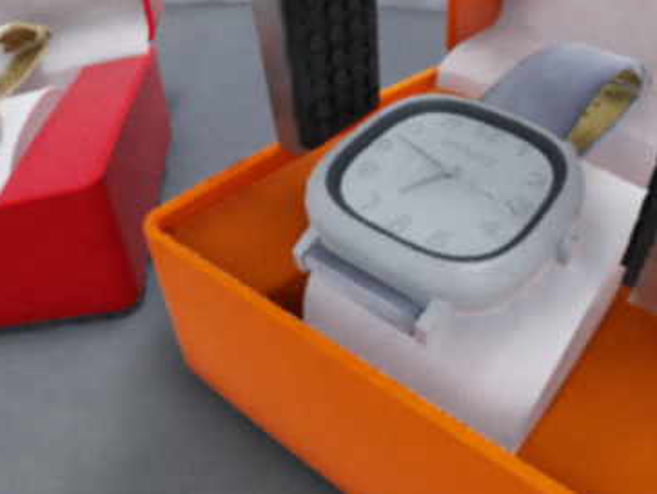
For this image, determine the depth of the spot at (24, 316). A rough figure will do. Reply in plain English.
It's about 12 cm away.
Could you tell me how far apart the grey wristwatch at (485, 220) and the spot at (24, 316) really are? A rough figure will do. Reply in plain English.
roughly 11 cm
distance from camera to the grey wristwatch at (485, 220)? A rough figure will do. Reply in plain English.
I'd say 6 cm.
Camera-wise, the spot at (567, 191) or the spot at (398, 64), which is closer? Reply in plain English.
It looks like the spot at (567, 191) is nearer.
